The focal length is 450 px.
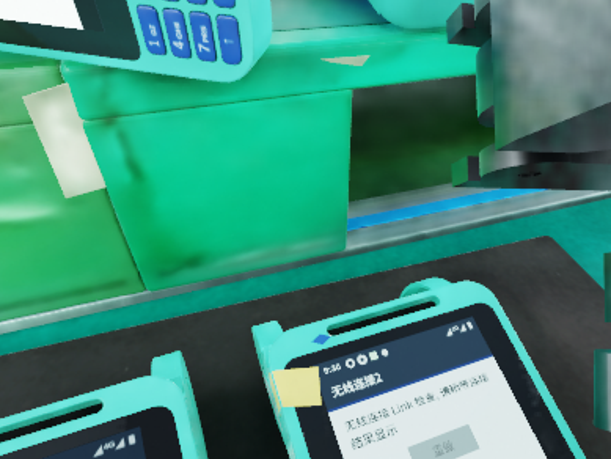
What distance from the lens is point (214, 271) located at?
234 mm

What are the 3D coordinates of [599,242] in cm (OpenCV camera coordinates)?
(17.8, 0.9, 25.9)

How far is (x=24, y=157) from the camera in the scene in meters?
0.18

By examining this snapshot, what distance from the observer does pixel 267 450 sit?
0.16 metres

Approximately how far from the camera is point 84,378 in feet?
0.61

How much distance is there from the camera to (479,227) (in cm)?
27.9

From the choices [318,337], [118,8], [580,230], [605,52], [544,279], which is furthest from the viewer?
[580,230]

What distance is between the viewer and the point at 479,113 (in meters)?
0.06

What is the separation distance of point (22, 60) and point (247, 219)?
10.0 cm

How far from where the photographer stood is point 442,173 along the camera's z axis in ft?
1.06

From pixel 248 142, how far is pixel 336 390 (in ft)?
0.39

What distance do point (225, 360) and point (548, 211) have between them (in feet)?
0.76

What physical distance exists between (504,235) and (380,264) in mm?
83

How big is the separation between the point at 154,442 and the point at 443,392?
0.08 meters

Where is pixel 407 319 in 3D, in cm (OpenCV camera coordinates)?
(3.1, 2.8, 13.2)

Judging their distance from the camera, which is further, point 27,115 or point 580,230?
point 580,230

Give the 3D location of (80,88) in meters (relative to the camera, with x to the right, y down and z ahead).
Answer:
(-0.077, -0.047, 0.171)

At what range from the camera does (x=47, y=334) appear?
8.53 inches

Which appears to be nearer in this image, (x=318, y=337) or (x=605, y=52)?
(x=605, y=52)

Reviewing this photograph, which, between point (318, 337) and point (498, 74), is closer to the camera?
point (498, 74)

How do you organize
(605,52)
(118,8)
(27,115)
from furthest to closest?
(27,115)
(118,8)
(605,52)

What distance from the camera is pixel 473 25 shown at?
6.4cm

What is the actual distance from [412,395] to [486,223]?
0.617 ft
